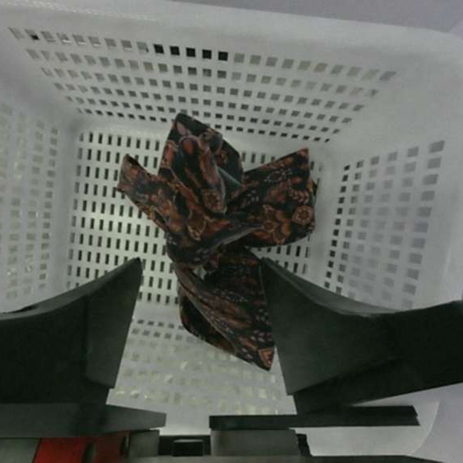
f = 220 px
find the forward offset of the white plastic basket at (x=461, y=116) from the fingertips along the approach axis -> 55 mm or so.
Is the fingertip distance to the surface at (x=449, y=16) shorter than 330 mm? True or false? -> true
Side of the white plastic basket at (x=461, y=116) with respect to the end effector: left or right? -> Right.
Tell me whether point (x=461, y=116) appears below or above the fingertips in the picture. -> Point (x=461, y=116) appears above the fingertips in the picture.
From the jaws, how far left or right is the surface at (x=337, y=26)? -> Close to 79 mm to the right.
